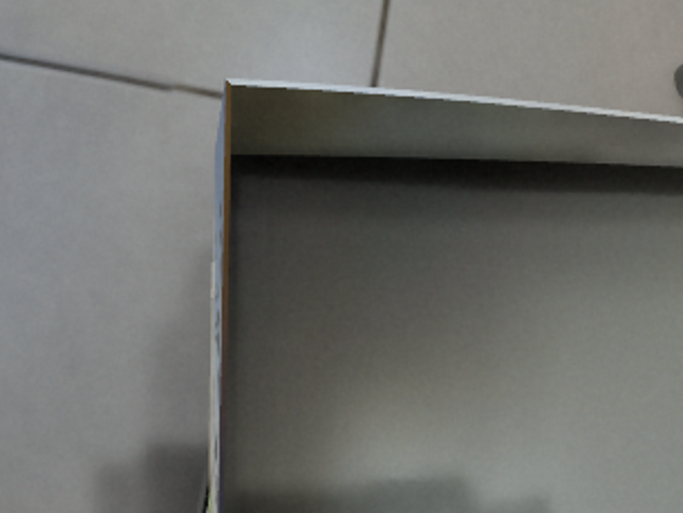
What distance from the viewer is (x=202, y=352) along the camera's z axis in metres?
0.199

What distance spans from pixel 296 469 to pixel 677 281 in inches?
3.24

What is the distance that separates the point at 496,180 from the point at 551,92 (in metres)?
0.136

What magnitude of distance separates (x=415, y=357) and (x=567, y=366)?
0.030 metres

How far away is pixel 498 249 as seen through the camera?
11.0 cm

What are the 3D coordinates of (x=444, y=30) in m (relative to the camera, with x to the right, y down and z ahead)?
(0.039, -0.080, 0.219)

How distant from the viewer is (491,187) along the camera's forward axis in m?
0.110

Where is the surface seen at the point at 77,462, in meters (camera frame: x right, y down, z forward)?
(-0.084, 0.070, 0.190)

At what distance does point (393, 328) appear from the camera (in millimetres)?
106

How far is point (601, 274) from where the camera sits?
11.4 centimetres

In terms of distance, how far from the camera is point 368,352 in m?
0.105

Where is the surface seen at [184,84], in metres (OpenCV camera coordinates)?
(-0.051, -0.057, 0.200)

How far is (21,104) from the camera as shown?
189 millimetres

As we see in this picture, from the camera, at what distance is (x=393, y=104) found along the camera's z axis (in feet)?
0.253

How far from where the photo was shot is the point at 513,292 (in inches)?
4.35

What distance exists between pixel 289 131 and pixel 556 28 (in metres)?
0.182

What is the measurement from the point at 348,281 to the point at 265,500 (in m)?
0.039
